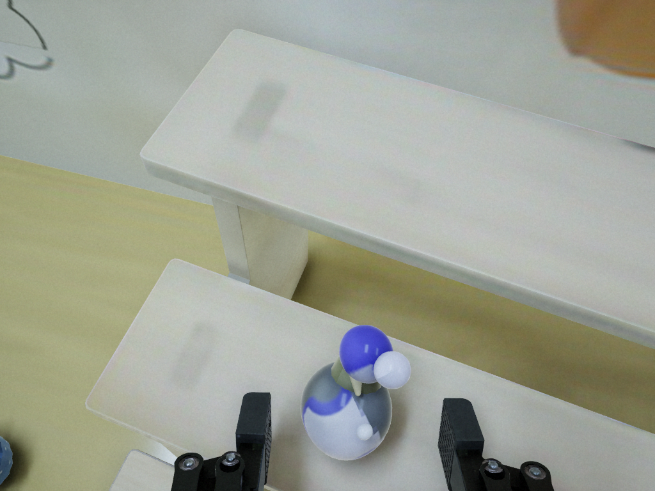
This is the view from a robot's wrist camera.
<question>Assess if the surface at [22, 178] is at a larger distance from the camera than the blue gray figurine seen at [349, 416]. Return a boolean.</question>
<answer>True</answer>
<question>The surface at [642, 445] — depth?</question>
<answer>0.202 m.</answer>
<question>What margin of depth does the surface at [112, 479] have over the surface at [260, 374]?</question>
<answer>0.089 m.</answer>
